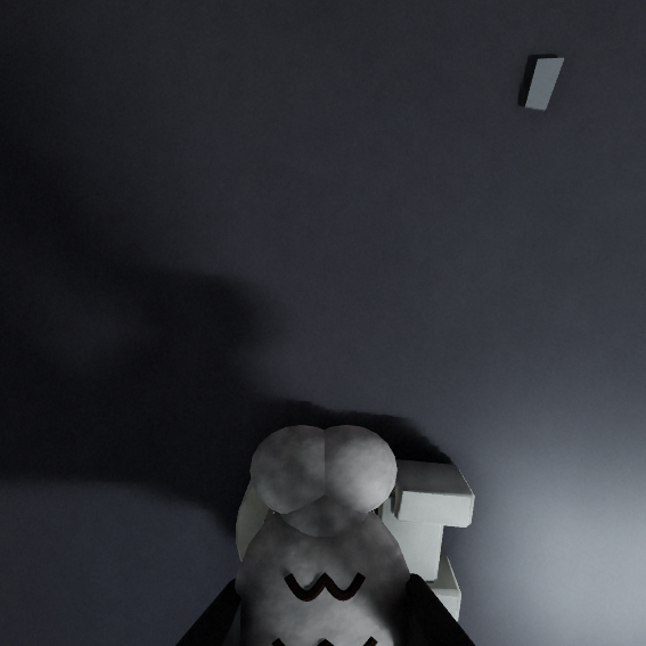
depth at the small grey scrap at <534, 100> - 122 millimetres
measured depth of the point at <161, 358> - 132 millimetres
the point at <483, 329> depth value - 130 millimetres
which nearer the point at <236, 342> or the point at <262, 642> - the point at <262, 642>
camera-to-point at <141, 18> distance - 124 millimetres
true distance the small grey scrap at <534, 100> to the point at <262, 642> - 117 millimetres
